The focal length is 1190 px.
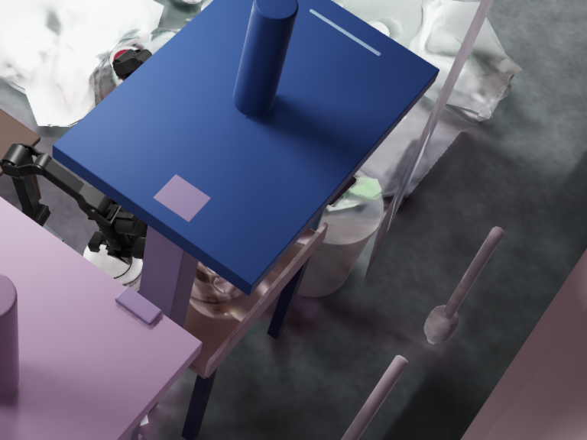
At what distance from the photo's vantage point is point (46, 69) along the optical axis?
4.415 meters

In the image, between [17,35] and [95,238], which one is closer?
[95,238]

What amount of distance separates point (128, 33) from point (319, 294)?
1319mm

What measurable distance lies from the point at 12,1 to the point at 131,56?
1359 millimetres

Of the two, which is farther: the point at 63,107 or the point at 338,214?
the point at 63,107

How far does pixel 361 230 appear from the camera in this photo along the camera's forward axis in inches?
155.88

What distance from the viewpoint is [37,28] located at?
14.810ft

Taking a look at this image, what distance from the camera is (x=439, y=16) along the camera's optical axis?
15.709ft

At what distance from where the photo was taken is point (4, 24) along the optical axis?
4.498 meters

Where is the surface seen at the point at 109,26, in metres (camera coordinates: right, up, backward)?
(-0.708, 0.746, -4.590)

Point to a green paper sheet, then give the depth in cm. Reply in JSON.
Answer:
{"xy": [369, 187], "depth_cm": 405.3}

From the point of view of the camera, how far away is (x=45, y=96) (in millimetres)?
4357

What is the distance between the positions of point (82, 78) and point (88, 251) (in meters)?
1.251

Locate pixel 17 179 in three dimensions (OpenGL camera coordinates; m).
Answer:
(-0.749, 0.111, -3.232)

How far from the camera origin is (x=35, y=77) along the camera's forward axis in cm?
440.5

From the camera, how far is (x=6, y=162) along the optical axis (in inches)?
124.62

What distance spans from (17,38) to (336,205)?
1410 millimetres

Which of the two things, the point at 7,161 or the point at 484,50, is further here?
the point at 484,50
